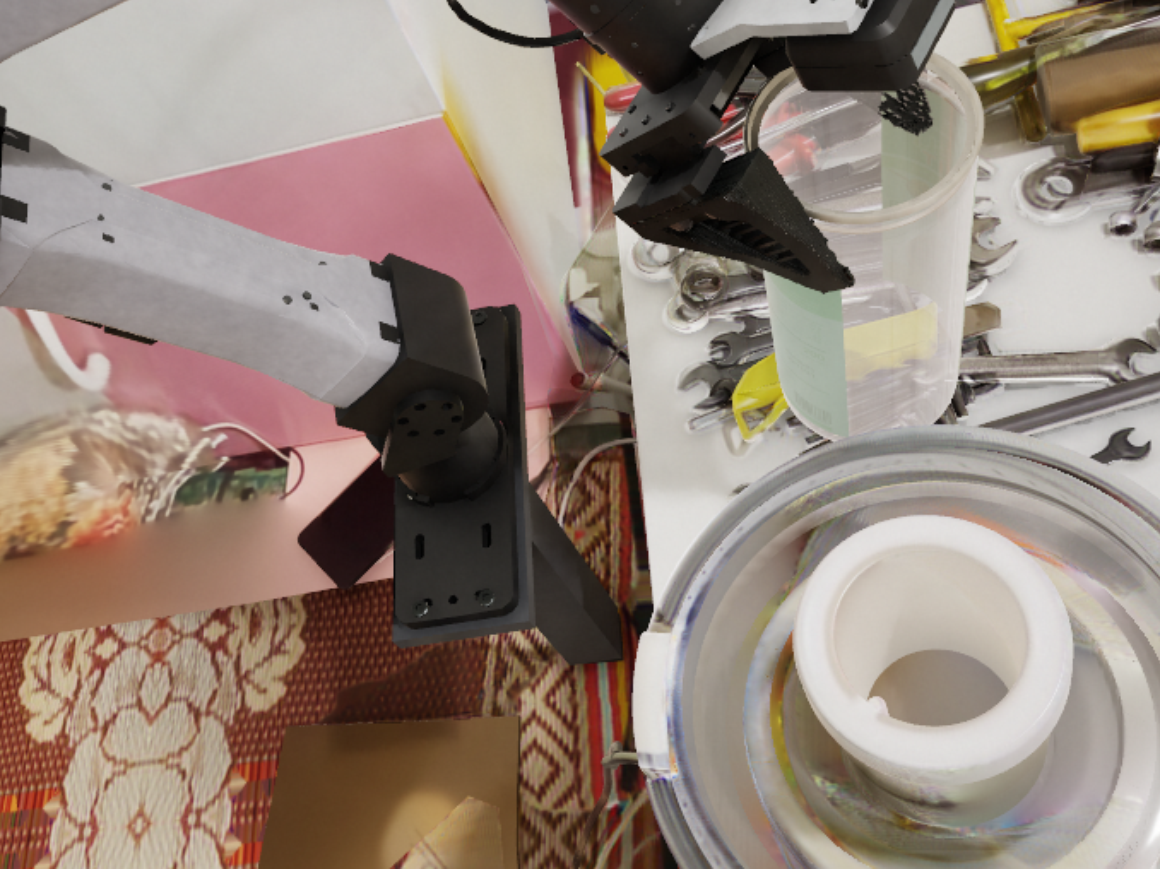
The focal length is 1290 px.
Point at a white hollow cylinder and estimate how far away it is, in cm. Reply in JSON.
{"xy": [905, 567], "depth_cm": 38.7}
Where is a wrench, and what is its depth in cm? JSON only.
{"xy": [729, 308], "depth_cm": 77.0}
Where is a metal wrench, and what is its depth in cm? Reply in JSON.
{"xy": [1066, 365], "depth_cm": 68.3}
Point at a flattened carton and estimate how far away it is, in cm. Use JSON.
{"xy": [334, 799], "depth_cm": 101.7}
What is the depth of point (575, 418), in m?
1.128
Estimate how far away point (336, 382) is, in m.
0.620
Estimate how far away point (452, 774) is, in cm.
99.7
